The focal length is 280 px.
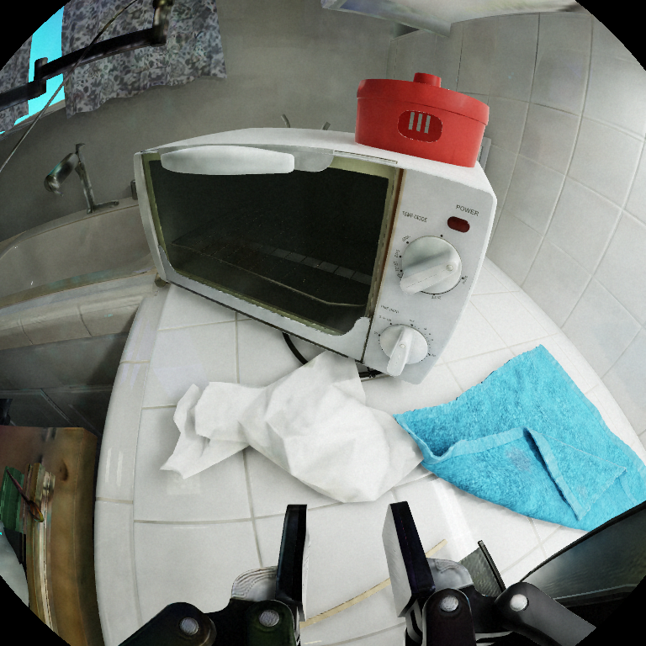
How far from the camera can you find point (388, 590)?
0.431ft

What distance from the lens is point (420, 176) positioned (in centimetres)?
14.3

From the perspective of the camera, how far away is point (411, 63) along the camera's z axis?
535 mm

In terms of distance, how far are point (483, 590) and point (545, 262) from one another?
46.0 cm

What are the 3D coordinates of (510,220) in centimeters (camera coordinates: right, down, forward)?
(34.6, -18.8, 41.7)

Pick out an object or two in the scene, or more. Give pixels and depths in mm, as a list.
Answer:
- red round container (389, 119): 175 mm
- thin wooden skewer (341, 607): 120 mm
- white toaster oven (334, 223): 190 mm
- blue cloth (582, 477): 165 mm
- white crumpled paper towel (341, 442): 198 mm

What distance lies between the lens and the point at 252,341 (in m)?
0.304

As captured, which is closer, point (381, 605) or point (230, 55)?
point (381, 605)

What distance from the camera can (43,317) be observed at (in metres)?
0.301

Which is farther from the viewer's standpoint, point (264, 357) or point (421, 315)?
point (264, 357)

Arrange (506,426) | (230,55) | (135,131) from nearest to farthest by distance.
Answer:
1. (506,426)
2. (230,55)
3. (135,131)

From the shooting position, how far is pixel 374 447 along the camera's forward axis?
0.688 feet

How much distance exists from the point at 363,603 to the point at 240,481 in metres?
0.134

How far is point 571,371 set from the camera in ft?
0.943

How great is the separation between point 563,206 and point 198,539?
596 millimetres

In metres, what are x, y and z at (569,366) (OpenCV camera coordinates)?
(0.356, 0.063, 0.295)

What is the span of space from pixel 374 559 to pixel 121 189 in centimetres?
111.6

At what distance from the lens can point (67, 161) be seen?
44.6cm
